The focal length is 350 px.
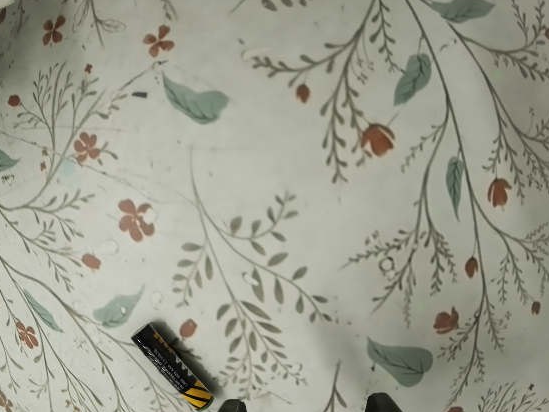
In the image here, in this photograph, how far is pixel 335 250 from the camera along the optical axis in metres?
0.12

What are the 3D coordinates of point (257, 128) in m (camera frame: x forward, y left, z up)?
(0.120, 0.006, 0.027)

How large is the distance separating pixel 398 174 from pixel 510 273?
0.216 ft

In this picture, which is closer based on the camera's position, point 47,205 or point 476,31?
point 476,31

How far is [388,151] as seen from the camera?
0.387 feet

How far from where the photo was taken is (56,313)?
137mm

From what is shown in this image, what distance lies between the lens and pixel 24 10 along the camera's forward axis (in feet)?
0.39

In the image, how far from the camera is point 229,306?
130 millimetres

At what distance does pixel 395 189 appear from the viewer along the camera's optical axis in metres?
0.12

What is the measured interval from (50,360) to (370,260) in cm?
16.2

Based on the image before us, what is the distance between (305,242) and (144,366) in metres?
0.09

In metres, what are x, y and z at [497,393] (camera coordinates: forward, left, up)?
(0.128, -0.108, -0.089)

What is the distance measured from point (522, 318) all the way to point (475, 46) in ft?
0.38

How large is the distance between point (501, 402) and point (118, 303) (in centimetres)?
18.8

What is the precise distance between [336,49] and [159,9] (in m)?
0.07

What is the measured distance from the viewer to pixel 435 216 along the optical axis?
12.0cm

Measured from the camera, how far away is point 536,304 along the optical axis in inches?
4.77

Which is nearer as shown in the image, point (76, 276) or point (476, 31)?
point (476, 31)

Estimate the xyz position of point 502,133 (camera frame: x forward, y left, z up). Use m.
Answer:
(0.113, -0.087, 0.029)

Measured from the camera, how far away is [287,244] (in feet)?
0.41
